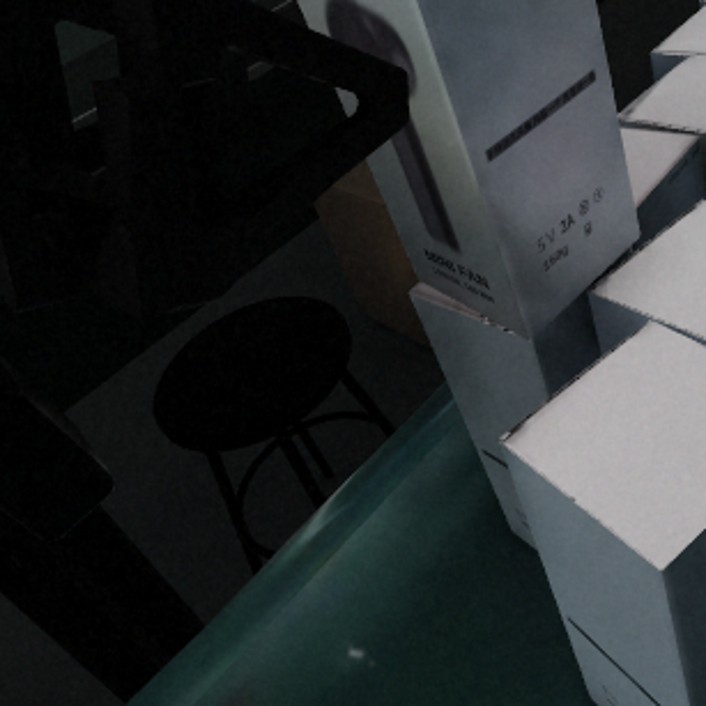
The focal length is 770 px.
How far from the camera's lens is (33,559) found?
28.99 inches

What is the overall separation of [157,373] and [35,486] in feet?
6.23

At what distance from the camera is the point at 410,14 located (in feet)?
0.67

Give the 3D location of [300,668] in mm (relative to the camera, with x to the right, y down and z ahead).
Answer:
(-25, 162, 427)

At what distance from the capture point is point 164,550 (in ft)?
5.23

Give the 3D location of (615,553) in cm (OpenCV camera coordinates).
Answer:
(7.6, 5.6, 21.9)

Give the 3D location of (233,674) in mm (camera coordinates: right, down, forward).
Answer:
(-60, 169, 440)

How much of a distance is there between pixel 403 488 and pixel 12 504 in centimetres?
30.6

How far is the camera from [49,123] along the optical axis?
244 millimetres

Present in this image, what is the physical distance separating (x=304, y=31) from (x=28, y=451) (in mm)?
124

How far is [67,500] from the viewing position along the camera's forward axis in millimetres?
218

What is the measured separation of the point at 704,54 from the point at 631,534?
305 millimetres

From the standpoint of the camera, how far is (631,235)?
290mm

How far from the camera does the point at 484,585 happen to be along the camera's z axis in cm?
41.9

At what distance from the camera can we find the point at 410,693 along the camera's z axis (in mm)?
393

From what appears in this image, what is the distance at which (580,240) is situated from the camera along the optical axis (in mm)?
273
